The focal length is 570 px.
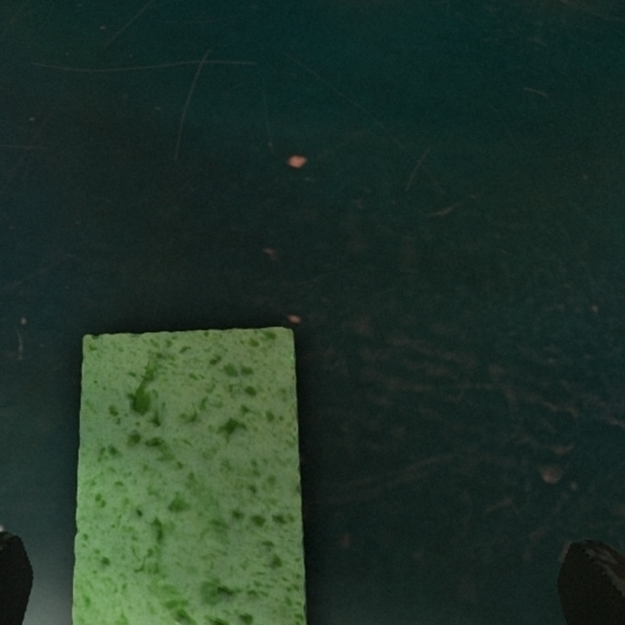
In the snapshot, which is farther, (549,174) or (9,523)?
(549,174)

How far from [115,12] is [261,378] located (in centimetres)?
17.0

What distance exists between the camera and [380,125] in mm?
227

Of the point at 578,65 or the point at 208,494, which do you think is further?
the point at 578,65

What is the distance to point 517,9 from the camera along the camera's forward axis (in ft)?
0.79

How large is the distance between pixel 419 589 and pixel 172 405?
101mm

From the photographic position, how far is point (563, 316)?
0.21m

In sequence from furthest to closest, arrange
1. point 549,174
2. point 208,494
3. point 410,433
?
1. point 549,174
2. point 410,433
3. point 208,494

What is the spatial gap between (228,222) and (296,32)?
88mm

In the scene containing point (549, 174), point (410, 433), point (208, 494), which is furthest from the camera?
point (549, 174)

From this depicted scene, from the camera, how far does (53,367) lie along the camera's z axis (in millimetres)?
199

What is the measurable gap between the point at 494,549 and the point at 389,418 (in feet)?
0.18

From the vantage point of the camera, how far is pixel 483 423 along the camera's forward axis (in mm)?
202

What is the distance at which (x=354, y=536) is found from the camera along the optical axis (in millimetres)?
191

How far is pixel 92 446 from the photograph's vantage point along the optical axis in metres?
0.17

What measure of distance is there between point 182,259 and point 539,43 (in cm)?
16.9

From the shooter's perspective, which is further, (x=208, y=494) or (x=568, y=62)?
(x=568, y=62)

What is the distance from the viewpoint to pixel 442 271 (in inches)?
8.43

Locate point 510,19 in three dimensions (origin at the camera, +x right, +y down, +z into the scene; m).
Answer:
(0.081, -0.121, 0.240)

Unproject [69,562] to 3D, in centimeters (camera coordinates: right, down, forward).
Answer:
(-8.2, 8.4, 18.5)

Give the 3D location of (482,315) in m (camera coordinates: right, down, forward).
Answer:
(0.061, 0.001, 0.211)

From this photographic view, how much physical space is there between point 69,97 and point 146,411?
0.445ft

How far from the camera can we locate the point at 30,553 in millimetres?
185
